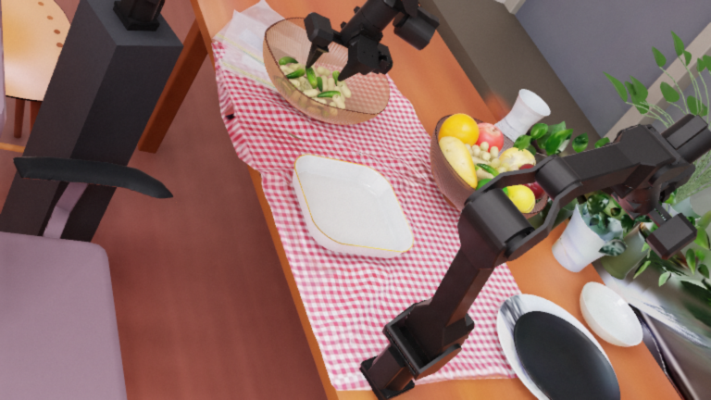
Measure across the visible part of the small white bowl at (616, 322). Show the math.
True size ≈ 14.2 cm
Opposite edges: (582, 289), (637, 344)
Apparent size = √((637 − 582)² + (344 − 289)²) = 78 px
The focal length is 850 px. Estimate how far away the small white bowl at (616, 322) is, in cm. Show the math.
Depth = focal length × true size ÷ apparent size = 850 × 14.2 ÷ 78 = 154.7 cm
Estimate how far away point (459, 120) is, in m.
1.60
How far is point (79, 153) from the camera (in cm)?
162.5
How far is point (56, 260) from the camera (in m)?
1.51
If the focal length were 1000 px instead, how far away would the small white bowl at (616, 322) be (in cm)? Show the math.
Depth = focal length × true size ÷ apparent size = 1000 × 14.2 ÷ 78 = 182.1 cm
